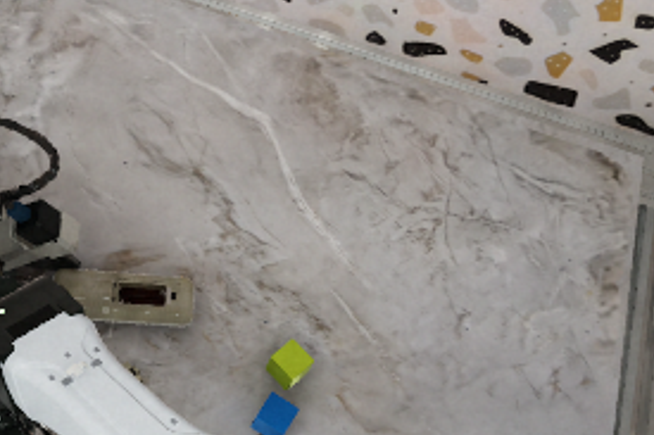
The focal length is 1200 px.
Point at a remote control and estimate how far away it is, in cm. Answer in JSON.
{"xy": [151, 305], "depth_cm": 112.0}
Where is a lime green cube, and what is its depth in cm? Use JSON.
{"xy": [281, 369], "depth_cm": 110.1}
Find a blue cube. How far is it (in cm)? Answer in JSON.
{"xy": [284, 414], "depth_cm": 107.8}
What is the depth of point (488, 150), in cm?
128.6
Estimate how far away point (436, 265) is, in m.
1.209
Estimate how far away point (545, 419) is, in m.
1.143
